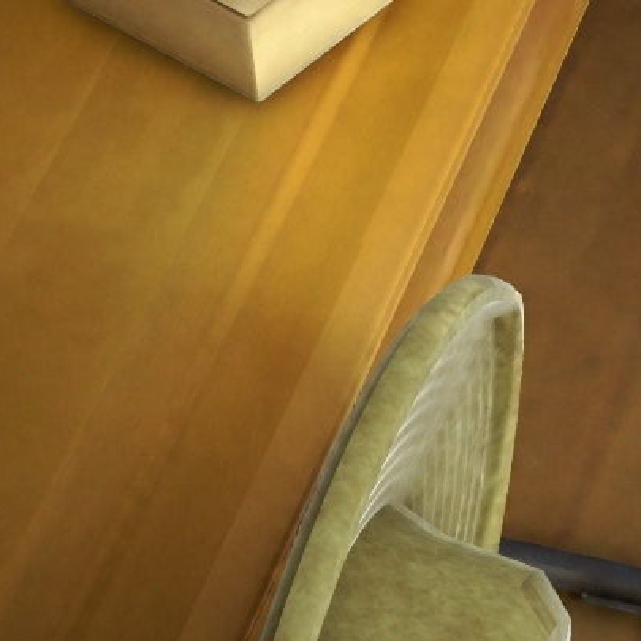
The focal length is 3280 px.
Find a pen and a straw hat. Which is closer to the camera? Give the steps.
Pen: pixel (637, 584), depth ≈ 103.1 cm
Straw hat: pixel (396, 592), depth ≈ 47.5 cm
Compare the depths: 47.5 < 103.1
Closer to the camera: straw hat
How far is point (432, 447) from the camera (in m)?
0.508
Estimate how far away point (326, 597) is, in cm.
43.3
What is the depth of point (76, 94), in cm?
60.1
